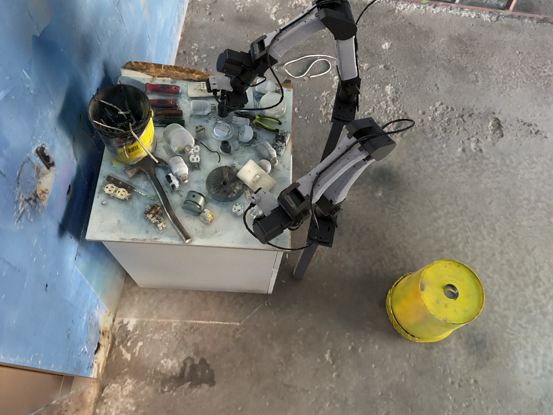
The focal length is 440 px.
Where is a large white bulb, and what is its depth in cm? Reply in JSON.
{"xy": [176, 138], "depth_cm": 137.3}
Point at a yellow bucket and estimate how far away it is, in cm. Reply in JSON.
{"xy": [433, 287], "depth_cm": 172.2}
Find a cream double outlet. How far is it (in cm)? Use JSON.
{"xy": [121, 195], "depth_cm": 135.0}
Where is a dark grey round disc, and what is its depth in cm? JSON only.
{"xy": [221, 191], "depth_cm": 139.5}
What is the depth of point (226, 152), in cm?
145.1
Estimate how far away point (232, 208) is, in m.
1.362
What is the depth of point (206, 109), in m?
1.486
